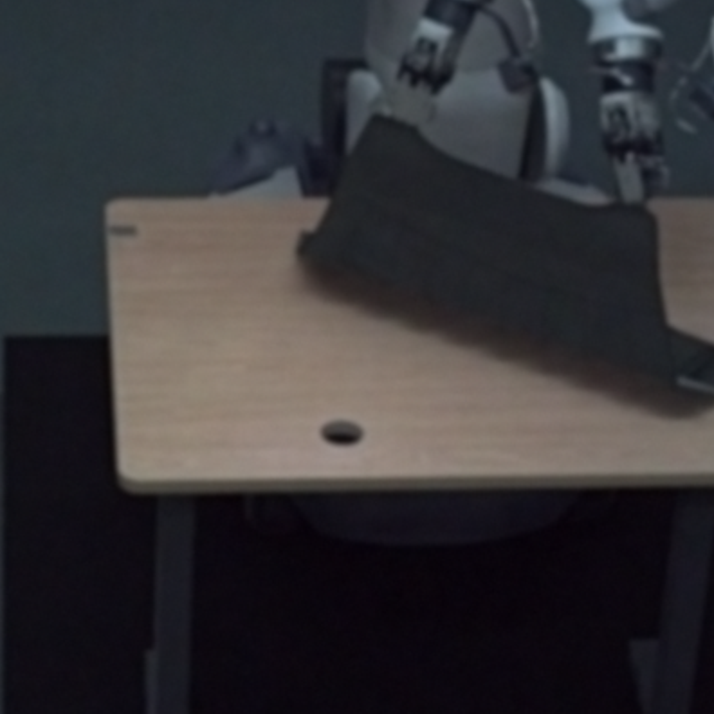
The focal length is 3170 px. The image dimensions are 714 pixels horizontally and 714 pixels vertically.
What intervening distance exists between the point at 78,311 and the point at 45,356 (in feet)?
0.472

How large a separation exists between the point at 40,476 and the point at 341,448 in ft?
3.462

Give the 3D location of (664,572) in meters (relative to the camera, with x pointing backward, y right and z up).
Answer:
(-4.372, 0.424, -0.297)

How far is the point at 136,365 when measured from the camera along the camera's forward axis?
11.939 ft

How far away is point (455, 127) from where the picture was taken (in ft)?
13.204

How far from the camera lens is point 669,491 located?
14.874 ft

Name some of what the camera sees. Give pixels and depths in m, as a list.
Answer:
- dark grey pleated skirt (384, 215): 3.650 m

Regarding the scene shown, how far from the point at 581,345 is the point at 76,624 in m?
0.954

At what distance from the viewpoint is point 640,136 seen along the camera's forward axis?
343.6cm

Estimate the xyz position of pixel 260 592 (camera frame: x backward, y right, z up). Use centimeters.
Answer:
(-429.0, -13.0, -31.7)

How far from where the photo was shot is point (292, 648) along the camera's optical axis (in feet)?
13.758

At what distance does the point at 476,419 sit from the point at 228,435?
0.284 meters

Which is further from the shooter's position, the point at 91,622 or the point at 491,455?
the point at 91,622

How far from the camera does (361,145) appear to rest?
3607 millimetres

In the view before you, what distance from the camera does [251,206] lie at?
12.957ft

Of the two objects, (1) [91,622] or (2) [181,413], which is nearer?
(2) [181,413]

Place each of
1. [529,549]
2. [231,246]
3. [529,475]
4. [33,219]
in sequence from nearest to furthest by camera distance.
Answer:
[529,475], [231,246], [529,549], [33,219]

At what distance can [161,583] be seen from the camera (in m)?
3.852
